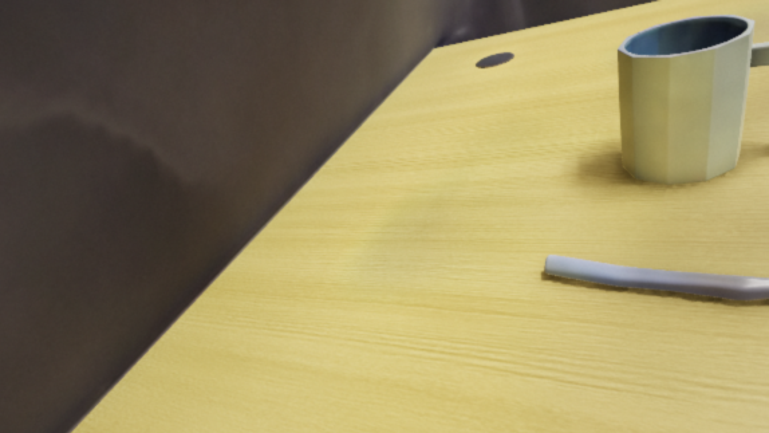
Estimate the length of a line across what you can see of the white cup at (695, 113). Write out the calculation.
Real size: about 12.9 cm
Edge pixels: (692, 17), (698, 182)
Apparent size = sqrt((698 - 692)^2 + (182 - 17)^2) = 165 px
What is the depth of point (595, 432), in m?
0.25
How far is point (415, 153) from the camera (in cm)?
59.8
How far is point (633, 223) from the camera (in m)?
0.37
